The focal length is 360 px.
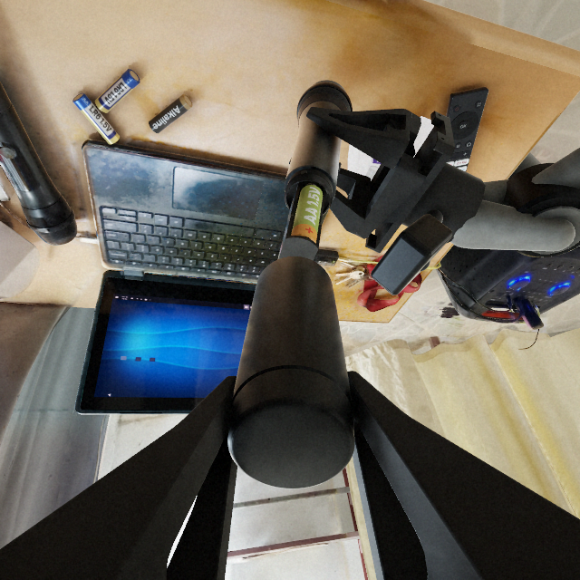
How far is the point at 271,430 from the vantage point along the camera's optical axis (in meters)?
0.085

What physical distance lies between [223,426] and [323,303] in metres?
0.055

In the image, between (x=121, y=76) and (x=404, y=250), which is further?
(x=121, y=76)

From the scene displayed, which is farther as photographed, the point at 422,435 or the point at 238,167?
the point at 238,167

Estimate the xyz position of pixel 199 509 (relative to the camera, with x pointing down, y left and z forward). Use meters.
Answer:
(0.055, 0.022, 0.090)

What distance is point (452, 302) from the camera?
98.1 centimetres

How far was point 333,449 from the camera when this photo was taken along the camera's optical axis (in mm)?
87

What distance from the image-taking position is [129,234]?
0.488 metres

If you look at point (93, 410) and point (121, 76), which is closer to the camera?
point (121, 76)

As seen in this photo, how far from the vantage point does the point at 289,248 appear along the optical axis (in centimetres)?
19.6

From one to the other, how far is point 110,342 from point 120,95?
0.311 meters

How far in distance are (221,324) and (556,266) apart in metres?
0.772

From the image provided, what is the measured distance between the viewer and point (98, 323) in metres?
0.505

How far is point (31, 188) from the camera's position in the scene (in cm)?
39.1

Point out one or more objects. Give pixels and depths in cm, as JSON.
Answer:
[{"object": "aa battery", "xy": [87, 108], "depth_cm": 35.8}, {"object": "black microphone", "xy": [27, 169], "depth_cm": 37.8}, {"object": "black battery cover", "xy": [265, 439], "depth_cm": 8.6}, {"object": "green battery", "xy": [304, 219], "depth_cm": 20.0}]

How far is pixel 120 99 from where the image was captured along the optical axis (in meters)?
0.356

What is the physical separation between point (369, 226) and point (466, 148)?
9.64 inches

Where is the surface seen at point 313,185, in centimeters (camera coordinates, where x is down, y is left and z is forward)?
(-6.5, -1.4, 22.4)
